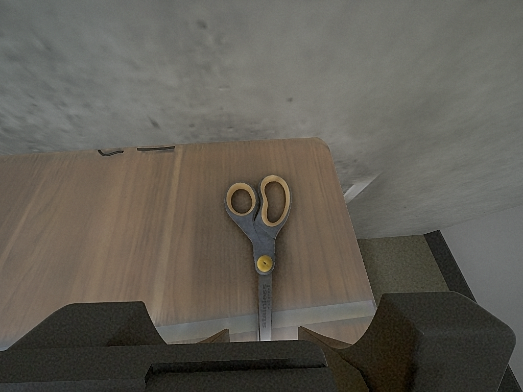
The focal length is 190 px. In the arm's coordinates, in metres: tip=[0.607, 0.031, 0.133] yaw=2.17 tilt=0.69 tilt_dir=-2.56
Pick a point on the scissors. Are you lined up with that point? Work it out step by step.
Scissors: at (261, 230)
Where the gripper would land if lowered straight down: (262, 322)
Offset right in the picture ≈ 0.001 m
Offset up in the picture ≈ 0.084 m
Picture right, in the arm's axes = (cos(yaw), sin(yaw)) = (cos(2.17), sin(2.17)) = (-0.564, 0.826)
Picture up, in the arm's axes = (-sin(yaw), cos(yaw)) = (-0.826, -0.564)
Move = offset right × picture right + offset up × picture up = 0.001 × (-0.564, 0.826) + 0.084 × (-0.826, -0.564) = (-0.070, -0.047) m
Target = tip + move = (0.607, 0.031) + (-0.070, -0.047) = (0.537, -0.016) m
Length of the move = √((-0.070)² + (-0.047)²) = 0.084 m
Lined up (within 0.02 m)? 0.084 ≥ 0.02, so no
